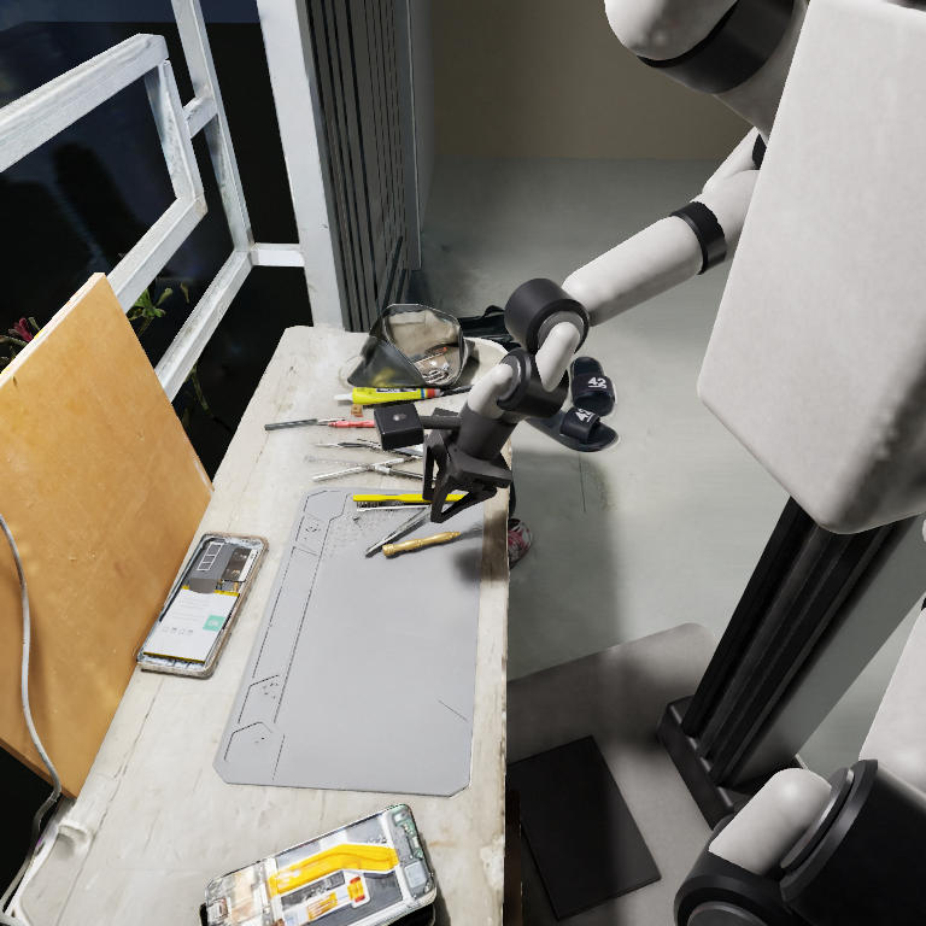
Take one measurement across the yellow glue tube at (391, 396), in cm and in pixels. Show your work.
Real span ≈ 12.8 cm
Opposite edges: (352, 396), (440, 396)
Span in the image = 440 - 352 = 88 px
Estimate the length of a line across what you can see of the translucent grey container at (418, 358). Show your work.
Real span ≈ 14.8 cm
Opposite edges: (367, 332), (458, 379)
Span in the image = sqrt((458 - 367)^2 + (379 - 332)^2) = 102 px
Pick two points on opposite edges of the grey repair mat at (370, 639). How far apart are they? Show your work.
Real span ≈ 23.4 cm
Opposite edges: (255, 633), (477, 646)
Span in the image = sqrt((477 - 255)^2 + (646 - 633)^2) = 222 px
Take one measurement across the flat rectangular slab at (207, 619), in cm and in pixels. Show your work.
Real span ≈ 7.1 cm
Opposite edges: (190, 652), (220, 595)
Span in the image = sqrt((220 - 190)^2 + (652 - 595)^2) = 64 px
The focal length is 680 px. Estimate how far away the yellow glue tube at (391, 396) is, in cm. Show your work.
Distance = focal length * real span / span in the image = 680 * 12.8 / 88 = 98.9 cm
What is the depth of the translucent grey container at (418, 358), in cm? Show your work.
Distance = focal length * real span / span in the image = 680 * 14.8 / 102 = 98.7 cm
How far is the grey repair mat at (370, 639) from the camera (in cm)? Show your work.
Distance = focal length * real span / span in the image = 680 * 23.4 / 222 = 71.7 cm
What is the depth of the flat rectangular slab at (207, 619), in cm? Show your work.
Distance = focal length * real span / span in the image = 680 * 7.1 / 64 = 75.4 cm
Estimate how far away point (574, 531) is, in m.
1.56
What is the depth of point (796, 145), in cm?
37.9
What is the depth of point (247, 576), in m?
0.77
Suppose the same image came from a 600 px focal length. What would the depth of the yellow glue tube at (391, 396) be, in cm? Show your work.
Distance = focal length * real span / span in the image = 600 * 12.8 / 88 = 87.3 cm
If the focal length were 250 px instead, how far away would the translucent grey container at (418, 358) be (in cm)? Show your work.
Distance = focal length * real span / span in the image = 250 * 14.8 / 102 = 36.3 cm
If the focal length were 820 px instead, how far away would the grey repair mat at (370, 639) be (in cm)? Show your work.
Distance = focal length * real span / span in the image = 820 * 23.4 / 222 = 86.4 cm
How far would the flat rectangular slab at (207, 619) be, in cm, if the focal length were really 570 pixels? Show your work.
Distance = focal length * real span / span in the image = 570 * 7.1 / 64 = 63.2 cm
